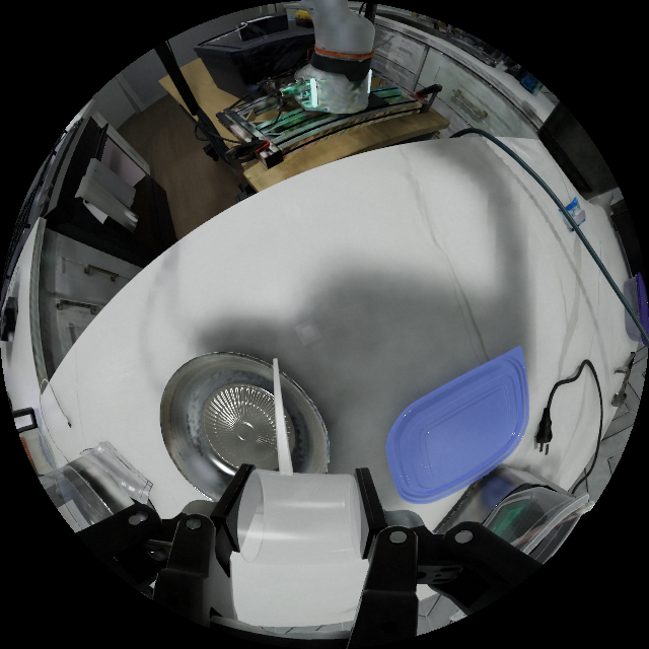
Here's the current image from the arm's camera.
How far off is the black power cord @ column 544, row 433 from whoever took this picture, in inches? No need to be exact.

The distance between the lens and the black power cord @ column 544, row 433 is 6 inches.

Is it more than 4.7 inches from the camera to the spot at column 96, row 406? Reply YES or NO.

YES

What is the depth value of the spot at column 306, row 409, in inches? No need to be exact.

The camera is separated from the spot at column 306, row 409 by 6 inches.

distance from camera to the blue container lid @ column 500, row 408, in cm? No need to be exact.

Measured from the camera, the blue container lid @ column 500, row 408 is 15 centimeters away.

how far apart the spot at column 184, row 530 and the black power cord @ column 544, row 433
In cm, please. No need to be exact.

A straight line from the spot at column 184, row 530 to the black power cord @ column 544, row 433 would be 32 centimeters long.

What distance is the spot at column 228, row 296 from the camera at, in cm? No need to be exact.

Looking through the camera, the spot at column 228, row 296 is about 17 centimeters away.

